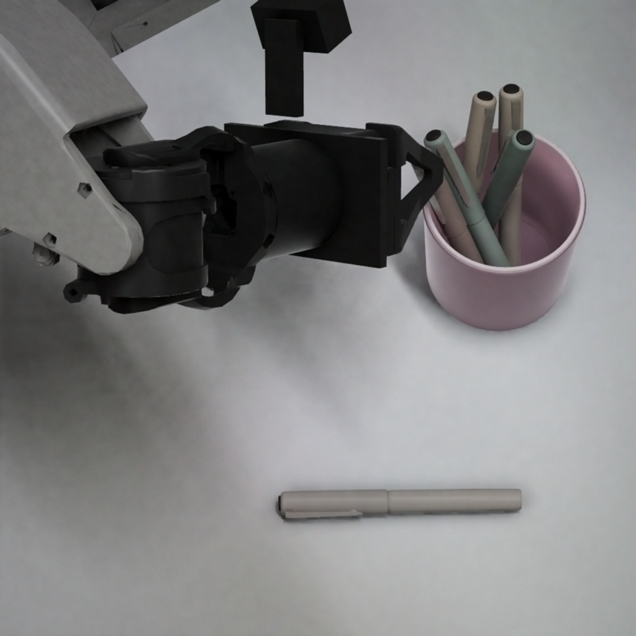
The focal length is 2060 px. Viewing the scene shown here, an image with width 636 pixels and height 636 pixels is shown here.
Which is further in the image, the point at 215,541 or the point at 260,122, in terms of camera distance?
the point at 260,122

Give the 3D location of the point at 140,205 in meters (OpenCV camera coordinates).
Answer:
(-0.081, -0.051, 0.935)

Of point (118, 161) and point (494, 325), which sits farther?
point (494, 325)

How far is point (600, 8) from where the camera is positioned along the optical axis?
4.324 feet

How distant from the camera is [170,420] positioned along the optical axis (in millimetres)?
1217

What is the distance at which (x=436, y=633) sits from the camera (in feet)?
3.808

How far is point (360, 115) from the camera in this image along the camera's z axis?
129.3 centimetres

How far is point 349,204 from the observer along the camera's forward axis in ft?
3.416

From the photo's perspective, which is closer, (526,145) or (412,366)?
(526,145)

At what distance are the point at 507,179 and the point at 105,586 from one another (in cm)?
32.4

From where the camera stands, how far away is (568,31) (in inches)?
51.65

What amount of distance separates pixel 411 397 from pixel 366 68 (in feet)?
0.737

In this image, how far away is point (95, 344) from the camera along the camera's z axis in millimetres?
1238

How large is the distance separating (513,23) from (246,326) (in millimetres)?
266

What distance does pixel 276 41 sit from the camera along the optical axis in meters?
1.033

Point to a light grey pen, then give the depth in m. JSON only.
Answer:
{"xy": [498, 497], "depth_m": 1.177}

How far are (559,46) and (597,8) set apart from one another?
0.123 ft

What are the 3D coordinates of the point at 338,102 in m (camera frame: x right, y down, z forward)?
(0.013, -0.135, 1.297)
